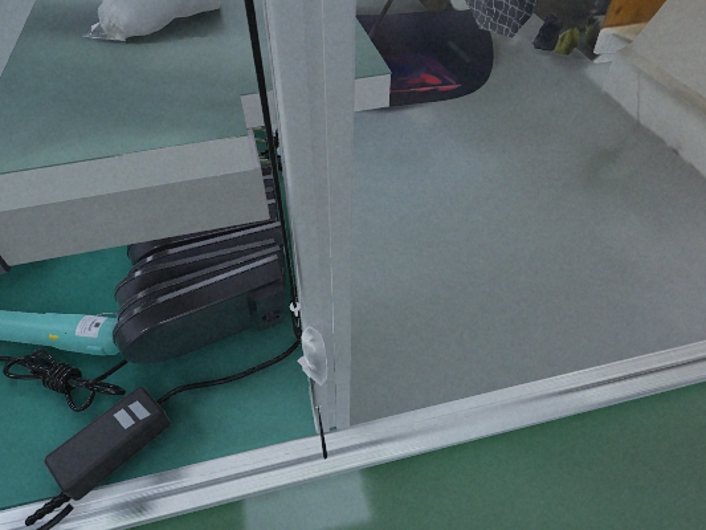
### How far is the black bundled cord located at [54, 369] from me, looking through this camera in millimeters? Digits only.
520

### please estimate depth for the black power brick located at [107, 449]
Use millimeters. Digits only.
456

### How far back from the lens is the spot at [77, 323] in millimeters? Digits only.
540

### Tell me the distance from the camera to the spot at [306, 526]. Use millimeters. Digits only.
449

### How far off is the teal electric screwdriver located at [15, 326] from whoever took this picture in millimeters? Digits only.
549

